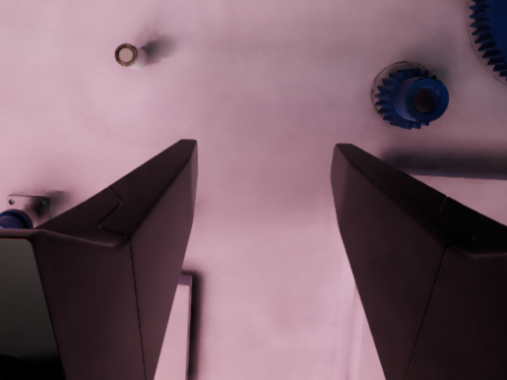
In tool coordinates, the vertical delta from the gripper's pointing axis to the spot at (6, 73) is 0.003 m up.
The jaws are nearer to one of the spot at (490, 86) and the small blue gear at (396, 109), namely the small blue gear at (396, 109).
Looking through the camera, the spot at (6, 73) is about 0.166 m away.
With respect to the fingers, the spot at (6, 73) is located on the left.
